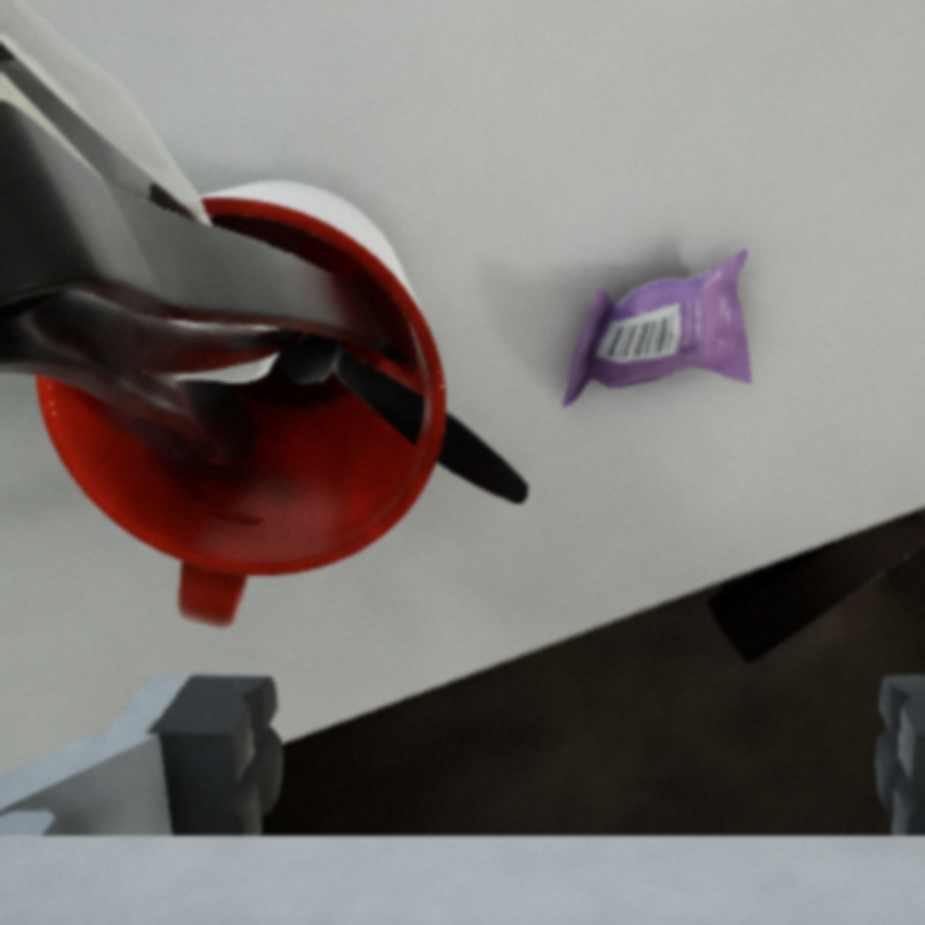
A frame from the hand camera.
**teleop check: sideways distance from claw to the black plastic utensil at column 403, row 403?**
From here, 0.049 meters left.

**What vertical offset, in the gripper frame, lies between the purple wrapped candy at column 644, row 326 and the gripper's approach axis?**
0.005 meters up.

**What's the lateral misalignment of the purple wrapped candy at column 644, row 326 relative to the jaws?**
For the purple wrapped candy at column 644, row 326: 0.014 meters right.

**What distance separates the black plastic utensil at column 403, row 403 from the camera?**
The black plastic utensil at column 403, row 403 sits about 0.302 meters away.

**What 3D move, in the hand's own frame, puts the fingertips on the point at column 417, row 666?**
The TCP reaches the point at column 417, row 666 after a tool-frame translation of 0.066 meters left, 0.121 meters down and 0.247 meters forward.

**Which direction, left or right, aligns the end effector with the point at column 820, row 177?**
It's right for the point at column 820, row 177.

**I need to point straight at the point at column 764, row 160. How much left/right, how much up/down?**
Move 0.053 meters right and 0.054 meters up.

